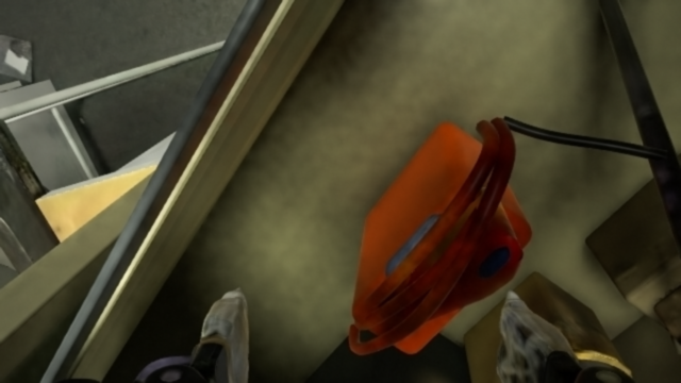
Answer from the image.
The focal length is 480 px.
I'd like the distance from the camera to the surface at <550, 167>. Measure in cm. 32.3 centimeters.
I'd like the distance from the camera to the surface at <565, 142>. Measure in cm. 20.2 centimeters.
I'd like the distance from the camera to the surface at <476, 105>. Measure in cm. 31.2 centimeters.
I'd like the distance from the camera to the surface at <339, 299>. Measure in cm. 38.8 centimeters.
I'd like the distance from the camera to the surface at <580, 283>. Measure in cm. 35.6 centimeters.
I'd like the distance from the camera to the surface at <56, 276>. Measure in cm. 18.0 centimeters.
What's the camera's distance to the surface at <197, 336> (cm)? About 42.2 centimeters from the camera.
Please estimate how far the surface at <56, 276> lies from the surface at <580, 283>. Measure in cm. About 33.9 centimeters, straight-line.
